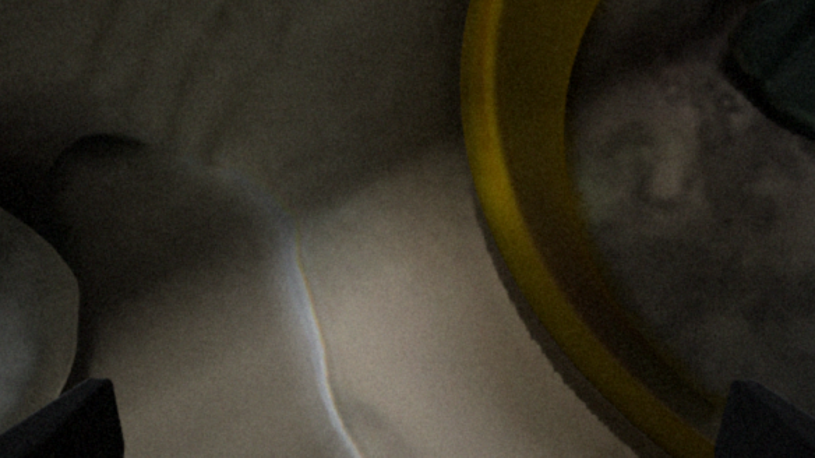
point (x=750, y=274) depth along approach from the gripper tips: 0.162 meters
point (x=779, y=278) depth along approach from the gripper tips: 0.158 meters
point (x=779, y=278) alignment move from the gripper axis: right 0.125 meters and down 0.088 meters
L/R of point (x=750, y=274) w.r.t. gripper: right
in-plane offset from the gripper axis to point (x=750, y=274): right 0.116 meters and down 0.089 meters
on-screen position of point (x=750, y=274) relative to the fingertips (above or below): above
